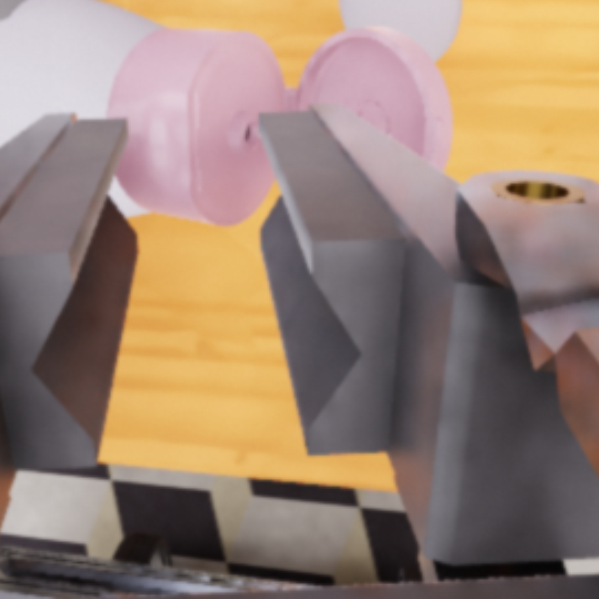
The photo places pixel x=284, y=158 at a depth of 3.3 inches.
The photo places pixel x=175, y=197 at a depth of 4.5 inches.
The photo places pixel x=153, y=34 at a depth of 4.6 inches.
